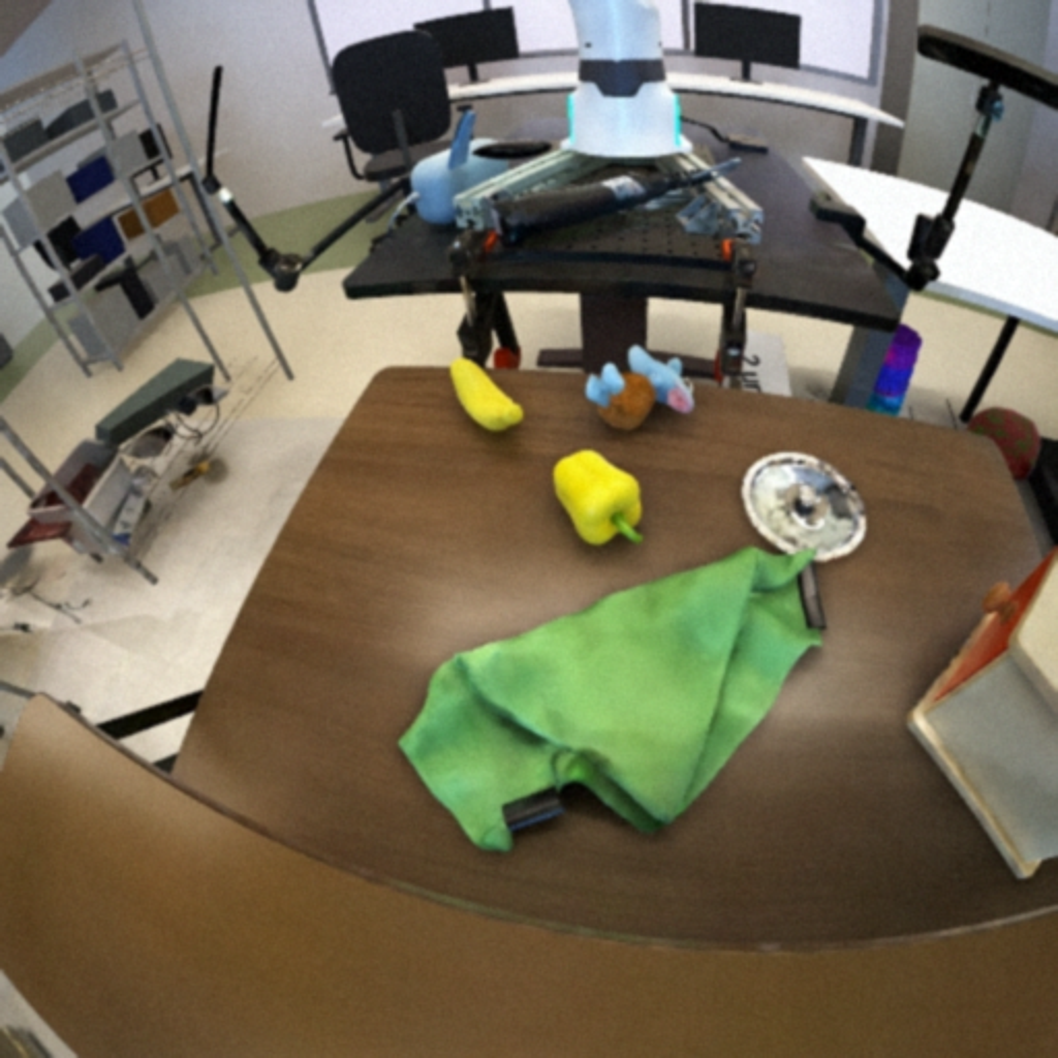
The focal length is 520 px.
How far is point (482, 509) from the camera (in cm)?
36.9
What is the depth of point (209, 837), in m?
0.132
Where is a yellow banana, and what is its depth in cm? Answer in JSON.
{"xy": [480, 393], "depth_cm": 40.6}
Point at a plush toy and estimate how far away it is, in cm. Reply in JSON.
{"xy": [631, 399], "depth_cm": 37.4}
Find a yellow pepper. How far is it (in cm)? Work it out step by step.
Position in the image: (577, 480)
Opposite edges: (594, 452), (600, 543)
Apparent span = √((600 − 594)² + (543 − 452)²) = 91 px
Actual span ≈ 6.0 cm
Distance = focal length × actual span / apparent span = 520 × 6.0 / 91 = 34.3 cm
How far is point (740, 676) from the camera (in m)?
0.275
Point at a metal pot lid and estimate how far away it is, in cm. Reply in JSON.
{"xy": [833, 523], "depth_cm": 32.7}
